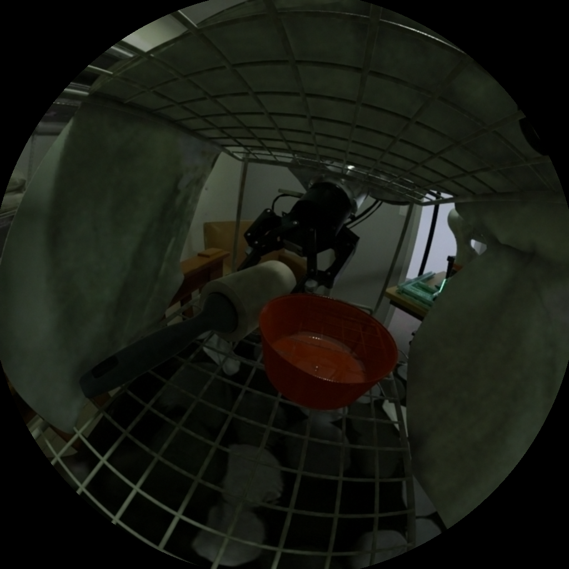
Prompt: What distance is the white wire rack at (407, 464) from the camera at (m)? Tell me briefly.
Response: The white wire rack at (407, 464) sits about 0.087 m away.

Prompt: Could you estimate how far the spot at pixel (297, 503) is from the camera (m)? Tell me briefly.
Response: The depth is 0.139 m.

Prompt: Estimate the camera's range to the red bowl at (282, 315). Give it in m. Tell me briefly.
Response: Close to 0.199 m.

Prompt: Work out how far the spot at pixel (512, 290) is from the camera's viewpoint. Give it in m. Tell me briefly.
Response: The camera is 0.088 m from the spot at pixel (512, 290).

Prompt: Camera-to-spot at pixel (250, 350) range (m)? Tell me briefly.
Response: Somewhere near 0.415 m.

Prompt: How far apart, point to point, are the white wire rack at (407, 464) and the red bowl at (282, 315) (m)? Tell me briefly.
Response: My estimate is 0.177 m.

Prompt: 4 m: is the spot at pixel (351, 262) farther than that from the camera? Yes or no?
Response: No.

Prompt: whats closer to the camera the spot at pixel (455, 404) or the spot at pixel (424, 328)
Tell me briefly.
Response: Looks like the spot at pixel (455, 404).

